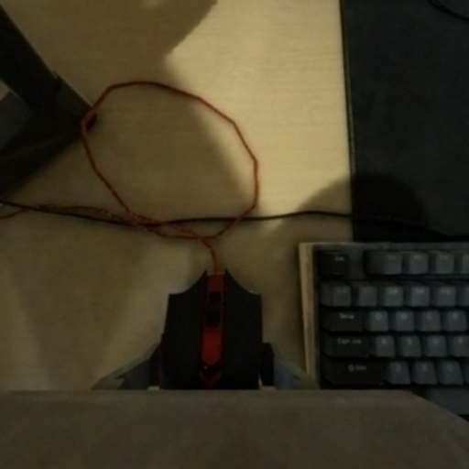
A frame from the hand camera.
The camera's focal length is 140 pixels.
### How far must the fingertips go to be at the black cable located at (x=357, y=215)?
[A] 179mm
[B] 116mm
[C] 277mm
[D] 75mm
[A] 179mm

